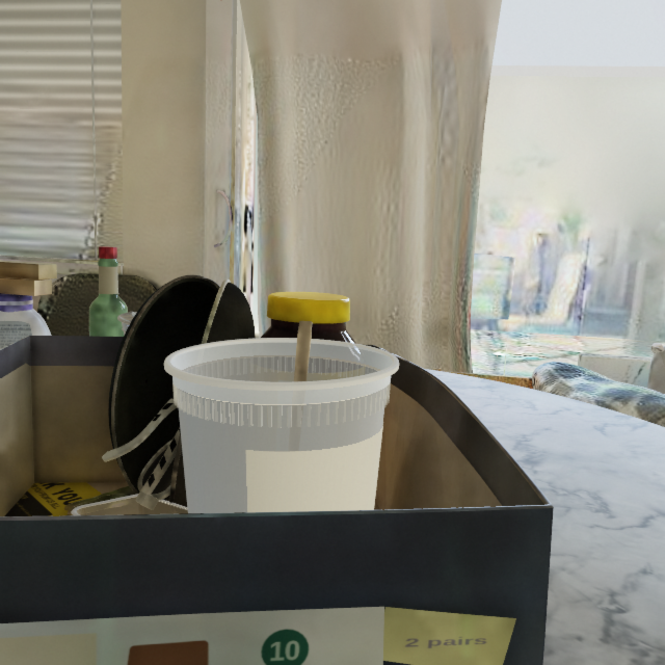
Relative to the camera, the spoon at (307, 326) sits at a depth of 36.1 centimetres.
The depth of the wooden block at (23, 285) is 57.6 centimetres.
Measured from the camera, point (563, 484) is 52.9 centimetres away.
Relative to the camera, the brown rectangular block at (40, 272) sits at a depth of 58.1 centimetres.
Point (405, 429) sits 42.7 centimetres from the camera.
Comparing point (533, 469) and point (587, 548), the more distant object is point (533, 469).
Looking at point (505, 587) and point (532, 464), the camera sits closer to point (505, 587).
From the lens, point (38, 330) is about 59.6 centimetres away.
